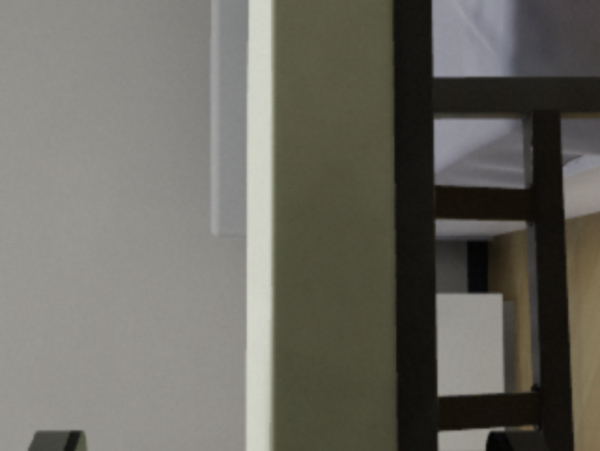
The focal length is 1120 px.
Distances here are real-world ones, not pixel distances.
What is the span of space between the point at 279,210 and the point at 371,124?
0.01m

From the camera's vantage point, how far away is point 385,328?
13.0 centimetres

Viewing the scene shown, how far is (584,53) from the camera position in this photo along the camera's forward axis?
49.76 inches

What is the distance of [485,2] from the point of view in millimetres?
1373

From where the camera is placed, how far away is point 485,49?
53.53 inches

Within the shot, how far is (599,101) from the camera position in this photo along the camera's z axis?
36.11 inches

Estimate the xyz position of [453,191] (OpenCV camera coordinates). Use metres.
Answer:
(0.118, -0.026, 0.868)

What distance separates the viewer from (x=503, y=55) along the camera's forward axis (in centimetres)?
127.7

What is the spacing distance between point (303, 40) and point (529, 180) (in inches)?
31.68

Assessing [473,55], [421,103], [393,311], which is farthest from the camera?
[473,55]

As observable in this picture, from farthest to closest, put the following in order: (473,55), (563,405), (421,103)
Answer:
(473,55), (563,405), (421,103)

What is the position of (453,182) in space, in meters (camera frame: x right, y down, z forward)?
(0.246, -0.069, 1.814)

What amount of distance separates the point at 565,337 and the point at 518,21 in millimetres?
492

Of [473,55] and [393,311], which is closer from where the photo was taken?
[393,311]

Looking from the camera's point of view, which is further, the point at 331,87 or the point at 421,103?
the point at 421,103

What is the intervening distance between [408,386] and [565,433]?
0.71 meters

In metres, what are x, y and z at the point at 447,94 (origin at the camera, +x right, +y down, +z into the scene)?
(0.119, -0.106, 0.908)

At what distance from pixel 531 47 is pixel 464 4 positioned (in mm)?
208

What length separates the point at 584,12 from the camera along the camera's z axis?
1267mm

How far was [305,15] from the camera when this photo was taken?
13.3 centimetres

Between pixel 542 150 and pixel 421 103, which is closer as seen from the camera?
pixel 421 103

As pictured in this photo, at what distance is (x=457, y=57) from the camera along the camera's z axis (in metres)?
1.50
